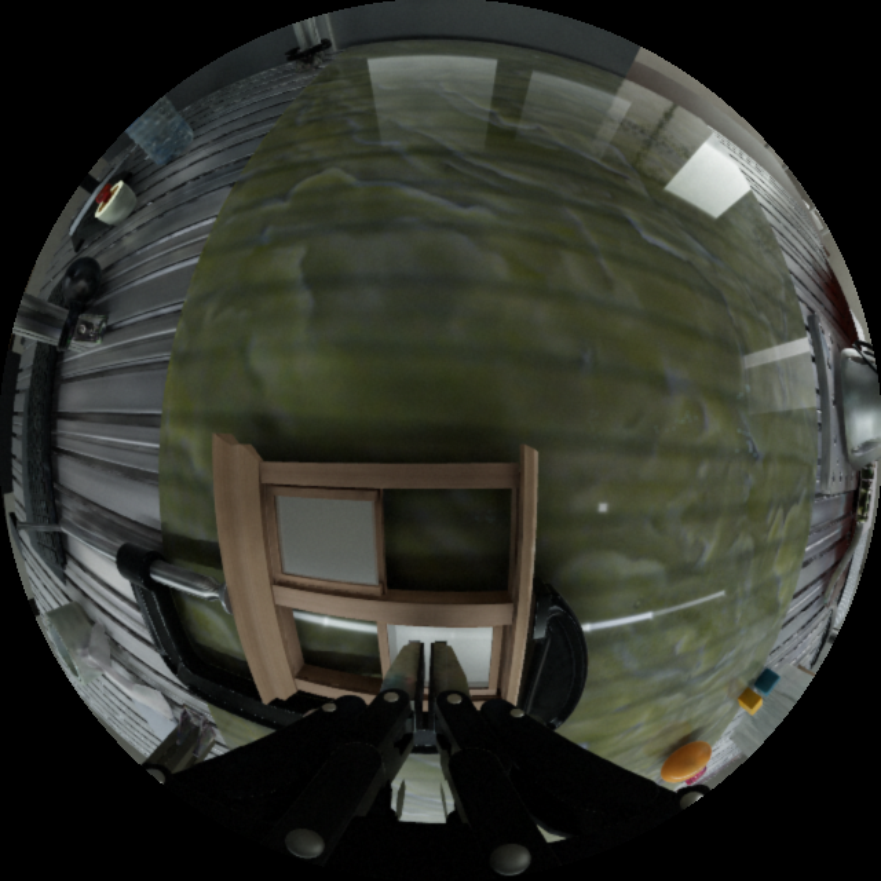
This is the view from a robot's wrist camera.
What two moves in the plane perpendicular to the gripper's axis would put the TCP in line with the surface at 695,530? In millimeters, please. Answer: right: 170 millimeters, up: 33 millimeters
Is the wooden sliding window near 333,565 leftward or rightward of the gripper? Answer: left
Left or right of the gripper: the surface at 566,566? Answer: right
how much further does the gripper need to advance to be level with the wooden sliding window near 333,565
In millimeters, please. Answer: 18 millimeters
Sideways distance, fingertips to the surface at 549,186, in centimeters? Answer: right: 7.9 centimeters
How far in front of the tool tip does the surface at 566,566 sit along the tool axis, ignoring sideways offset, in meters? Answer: 0.033 meters
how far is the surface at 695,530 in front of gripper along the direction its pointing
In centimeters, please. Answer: 3.4 centimeters
